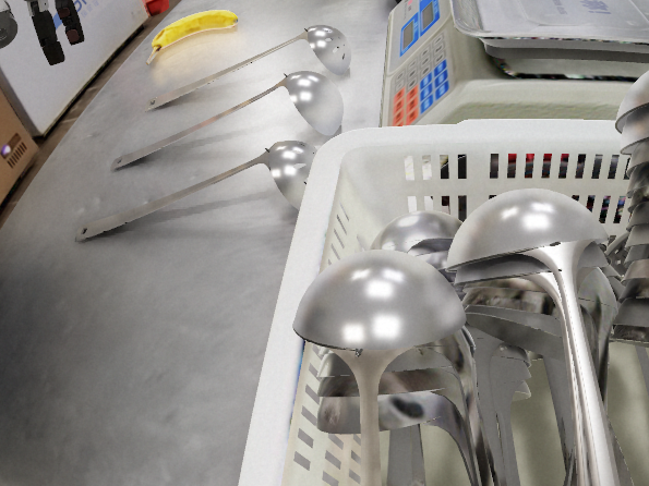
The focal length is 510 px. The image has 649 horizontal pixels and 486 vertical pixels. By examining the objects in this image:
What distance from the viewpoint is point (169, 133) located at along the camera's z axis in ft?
1.93

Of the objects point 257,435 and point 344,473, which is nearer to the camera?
point 257,435

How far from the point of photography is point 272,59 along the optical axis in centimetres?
65.9

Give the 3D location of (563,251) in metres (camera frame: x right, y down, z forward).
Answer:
(0.085, 0.002, 0.168)

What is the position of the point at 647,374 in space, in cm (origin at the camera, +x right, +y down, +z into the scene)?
(20.8, 8.3, 27.2)

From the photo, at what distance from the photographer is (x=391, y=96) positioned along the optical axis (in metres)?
0.48

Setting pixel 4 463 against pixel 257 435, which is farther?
pixel 4 463

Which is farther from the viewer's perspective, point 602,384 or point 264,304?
point 264,304

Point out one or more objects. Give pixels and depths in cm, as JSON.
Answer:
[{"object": "silver rectangular tray", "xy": [567, 0], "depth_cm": 38.4}, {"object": "silver solid ladle", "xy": [398, 288], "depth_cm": 18.3}]

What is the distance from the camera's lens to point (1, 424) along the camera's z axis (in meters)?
0.36

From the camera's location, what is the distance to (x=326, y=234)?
266mm

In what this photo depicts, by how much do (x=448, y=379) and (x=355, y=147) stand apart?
0.543 ft

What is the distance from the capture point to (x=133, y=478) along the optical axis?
0.31 meters

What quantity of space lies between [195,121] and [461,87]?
1.135 ft

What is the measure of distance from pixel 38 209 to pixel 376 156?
17.90 inches

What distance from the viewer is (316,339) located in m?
0.19

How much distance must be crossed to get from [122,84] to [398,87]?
0.47 metres

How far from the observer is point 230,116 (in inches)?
22.88
